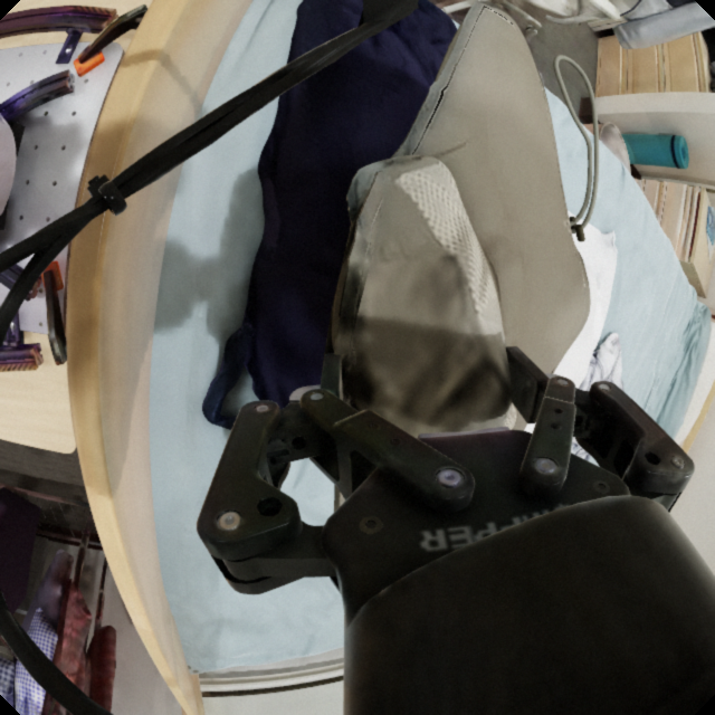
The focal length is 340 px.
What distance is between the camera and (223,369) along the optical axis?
0.990ft

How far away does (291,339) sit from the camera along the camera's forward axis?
0.294m

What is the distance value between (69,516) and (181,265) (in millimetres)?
1692

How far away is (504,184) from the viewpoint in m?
0.158

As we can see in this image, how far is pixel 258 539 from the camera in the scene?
64 millimetres

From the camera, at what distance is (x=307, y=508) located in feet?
1.428

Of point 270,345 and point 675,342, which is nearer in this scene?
point 270,345

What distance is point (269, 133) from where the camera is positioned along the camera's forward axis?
0.804 ft

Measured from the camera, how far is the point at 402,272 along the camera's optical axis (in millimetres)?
142

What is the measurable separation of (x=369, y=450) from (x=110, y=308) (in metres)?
0.147

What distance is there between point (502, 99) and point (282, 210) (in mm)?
195

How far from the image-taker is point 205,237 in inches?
10.39

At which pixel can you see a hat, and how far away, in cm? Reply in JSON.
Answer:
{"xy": [465, 268], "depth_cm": 13.5}

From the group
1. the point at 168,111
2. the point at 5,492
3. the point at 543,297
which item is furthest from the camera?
the point at 5,492

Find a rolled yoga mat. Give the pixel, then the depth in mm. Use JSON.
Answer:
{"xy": [650, 148], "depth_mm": 986}

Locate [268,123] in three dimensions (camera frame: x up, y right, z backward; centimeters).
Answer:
(20.5, -7.8, -24.1)

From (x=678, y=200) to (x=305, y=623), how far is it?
2072 millimetres

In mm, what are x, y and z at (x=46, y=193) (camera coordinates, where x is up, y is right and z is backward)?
(175, -333, -222)

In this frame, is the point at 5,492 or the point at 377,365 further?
the point at 5,492
